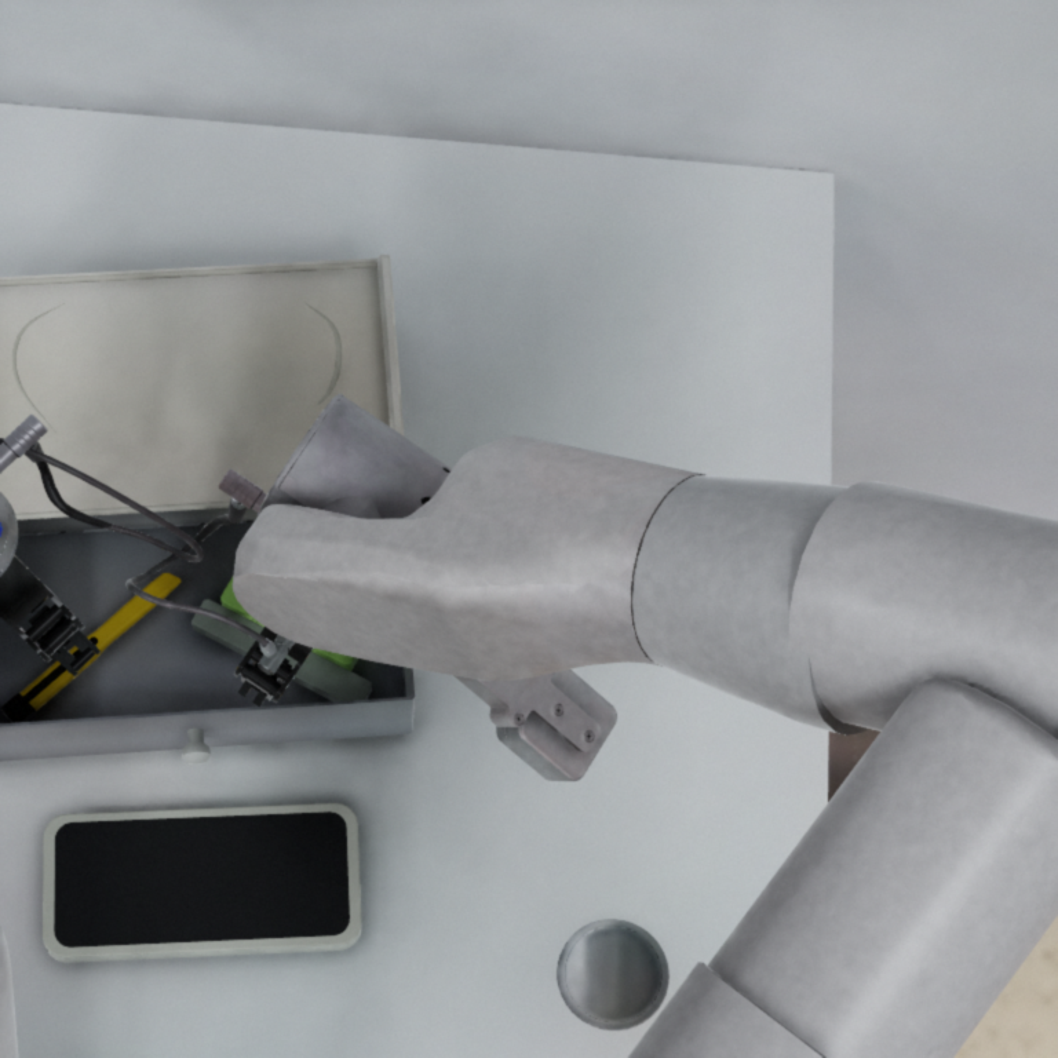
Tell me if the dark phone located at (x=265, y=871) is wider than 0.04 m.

Yes.

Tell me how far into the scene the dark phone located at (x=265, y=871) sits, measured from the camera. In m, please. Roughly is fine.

About 1.4 m.

